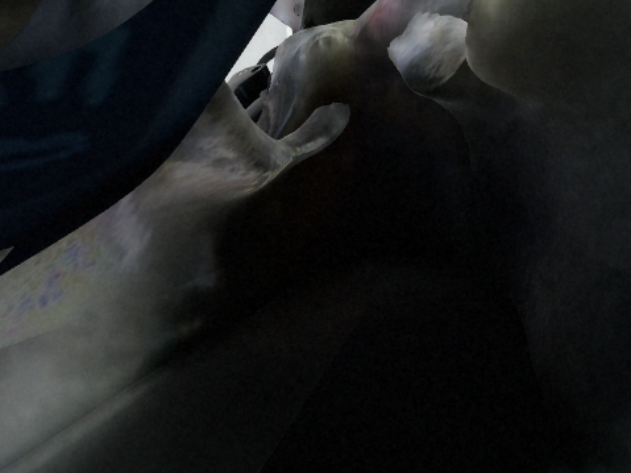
<question>what is distance of the spot at pixel [357, 128] to the camera
Tell me briefly.</question>
<answer>Close to 3.5 inches.</answer>
<question>How far away does the spot at pixel [106, 445] sit from the point where this was shot? Tell me briefly.</question>
<answer>Somewhere near 1.4 inches.</answer>
<question>Tell me the distance from the viewpoint to the spot at pixel [395, 136]. Tell me briefly.</question>
<answer>3.3 inches.</answer>
<question>Need depth of the spot at pixel [423, 256] from the camera. Tell me briefly.</question>
<answer>Estimated at 3.6 inches.</answer>
<question>From the camera, how far is the spot at pixel [294, 453]? Answer in a sentence.</question>
<answer>That's 1.2 inches.</answer>
<question>What's the spatial distance between the spot at pixel [294, 453] and the spot at pixel [395, 136]? Answer in a sentence.</question>
<answer>They're about 3.3 inches apart.</answer>
<question>How far back from the lens is the spot at pixel [293, 468]? Answer in a sentence.</question>
<answer>It's 1.1 inches away.</answer>
<question>What is the depth value of the spot at pixel [560, 11]? Answer in a sentence.</question>
<answer>It's roughly 0.7 inches from the lens.</answer>
